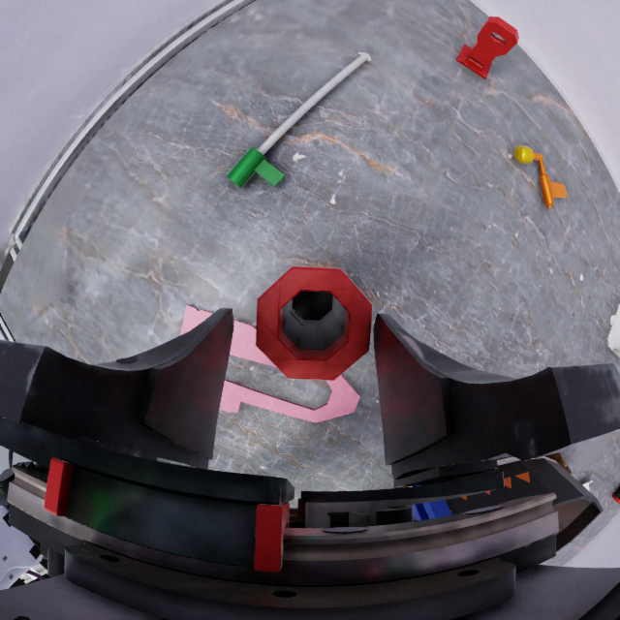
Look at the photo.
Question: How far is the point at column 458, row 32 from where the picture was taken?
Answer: 21 centimeters

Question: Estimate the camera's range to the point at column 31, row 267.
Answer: 25 centimeters

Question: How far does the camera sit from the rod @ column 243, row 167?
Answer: 22 centimeters

